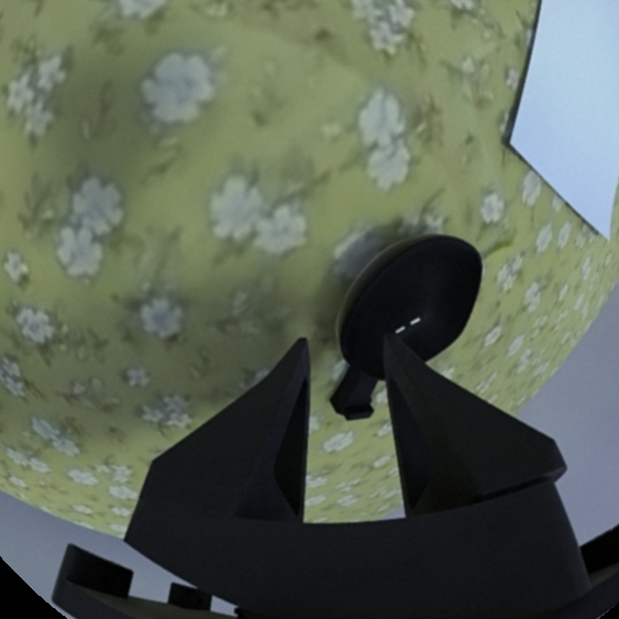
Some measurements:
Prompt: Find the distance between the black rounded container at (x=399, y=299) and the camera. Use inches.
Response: 5.4in.

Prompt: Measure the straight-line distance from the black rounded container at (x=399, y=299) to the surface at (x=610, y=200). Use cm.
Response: 25.9cm.

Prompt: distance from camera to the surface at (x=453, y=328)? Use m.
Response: 0.142m.

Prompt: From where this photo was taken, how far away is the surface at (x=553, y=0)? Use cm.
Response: 6.4cm.

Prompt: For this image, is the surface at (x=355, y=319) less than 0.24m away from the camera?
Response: Yes.

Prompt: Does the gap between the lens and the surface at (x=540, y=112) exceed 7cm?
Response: Yes.

